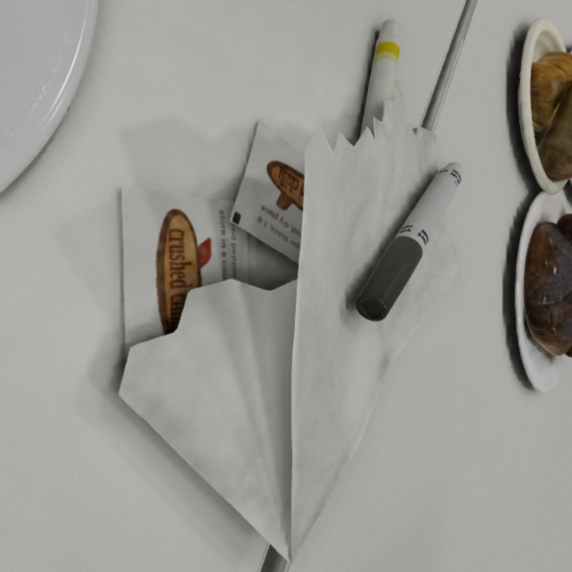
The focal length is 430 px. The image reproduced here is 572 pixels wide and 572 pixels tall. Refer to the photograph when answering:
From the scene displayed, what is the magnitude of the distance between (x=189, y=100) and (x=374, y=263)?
10.6 cm

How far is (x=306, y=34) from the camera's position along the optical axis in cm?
18.2

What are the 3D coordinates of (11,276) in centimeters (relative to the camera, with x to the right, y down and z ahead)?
(-7.0, -0.2, 10.8)

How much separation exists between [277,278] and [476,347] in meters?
0.204

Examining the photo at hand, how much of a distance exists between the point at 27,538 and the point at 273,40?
0.605 ft

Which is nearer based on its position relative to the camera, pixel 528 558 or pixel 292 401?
pixel 292 401

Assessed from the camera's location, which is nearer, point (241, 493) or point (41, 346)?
point (41, 346)

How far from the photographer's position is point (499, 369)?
0.342 metres

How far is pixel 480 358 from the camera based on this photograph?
315 mm

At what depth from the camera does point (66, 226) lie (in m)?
0.117

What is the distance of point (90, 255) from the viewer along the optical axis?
12.2cm

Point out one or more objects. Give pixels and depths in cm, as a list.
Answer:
- white paper napkin (276, 371): 14.9 cm

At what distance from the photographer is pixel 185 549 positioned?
0.144 metres

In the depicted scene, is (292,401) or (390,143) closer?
(292,401)

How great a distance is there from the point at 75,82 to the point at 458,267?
235 mm

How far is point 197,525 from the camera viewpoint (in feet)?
0.484

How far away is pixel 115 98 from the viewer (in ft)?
0.413

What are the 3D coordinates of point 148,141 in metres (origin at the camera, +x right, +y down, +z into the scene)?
(-0.043, -0.045, 0.133)
